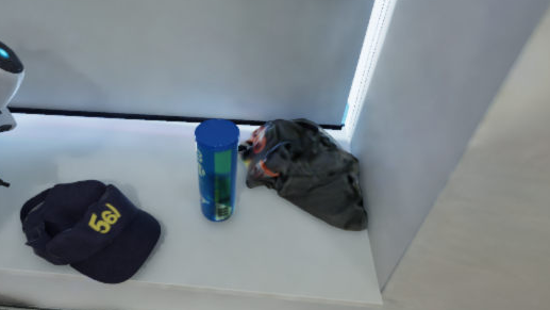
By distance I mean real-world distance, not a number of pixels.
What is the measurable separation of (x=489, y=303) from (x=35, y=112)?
1.069m

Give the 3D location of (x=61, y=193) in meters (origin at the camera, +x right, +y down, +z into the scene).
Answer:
(-0.429, 0.075, 0.689)

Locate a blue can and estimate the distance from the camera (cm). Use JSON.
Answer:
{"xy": [215, 177], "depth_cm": 62.8}

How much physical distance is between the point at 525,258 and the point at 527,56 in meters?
0.356

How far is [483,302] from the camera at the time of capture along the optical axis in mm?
651

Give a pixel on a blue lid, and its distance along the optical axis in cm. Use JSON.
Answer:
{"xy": [205, 139], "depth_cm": 59.2}

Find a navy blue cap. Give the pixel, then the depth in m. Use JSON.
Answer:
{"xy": [116, 247], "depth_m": 0.614}

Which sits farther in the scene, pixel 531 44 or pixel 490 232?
pixel 490 232

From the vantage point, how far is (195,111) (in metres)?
0.886

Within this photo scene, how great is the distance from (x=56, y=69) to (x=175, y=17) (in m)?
0.317

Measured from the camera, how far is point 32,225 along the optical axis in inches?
25.40

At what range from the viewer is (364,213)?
2.482 ft

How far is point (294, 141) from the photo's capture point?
80.1 cm

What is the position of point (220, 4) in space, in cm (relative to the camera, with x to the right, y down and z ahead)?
(-11.2, -30.5, 70.6)

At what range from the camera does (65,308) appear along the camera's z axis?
730mm

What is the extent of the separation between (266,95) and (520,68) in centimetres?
57.3

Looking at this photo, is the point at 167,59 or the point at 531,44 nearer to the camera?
the point at 531,44

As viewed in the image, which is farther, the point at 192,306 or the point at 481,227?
the point at 192,306

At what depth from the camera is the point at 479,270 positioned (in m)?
0.585

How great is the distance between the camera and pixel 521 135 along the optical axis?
1.332 feet
